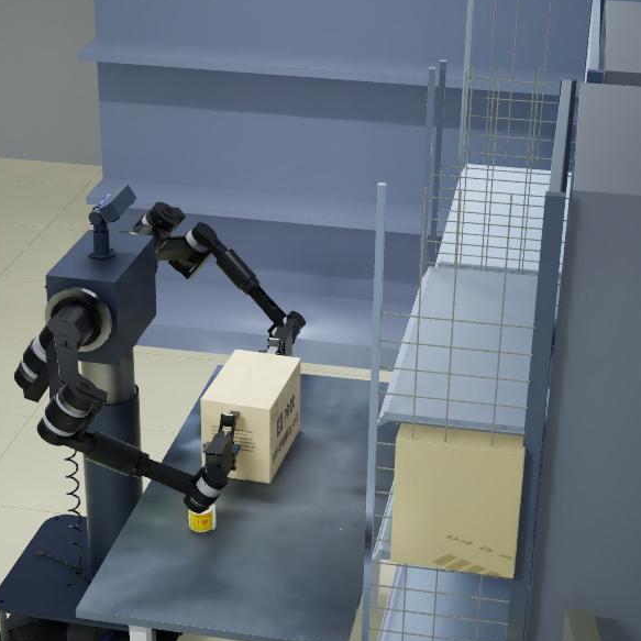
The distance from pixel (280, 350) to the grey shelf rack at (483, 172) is 2.4 feet.
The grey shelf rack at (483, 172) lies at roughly 12.9 feet from the camera.
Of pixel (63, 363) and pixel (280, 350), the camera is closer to pixel (63, 363).
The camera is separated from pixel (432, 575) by 10.6 feet.
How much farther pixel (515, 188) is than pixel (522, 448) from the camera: 3.9 feet.
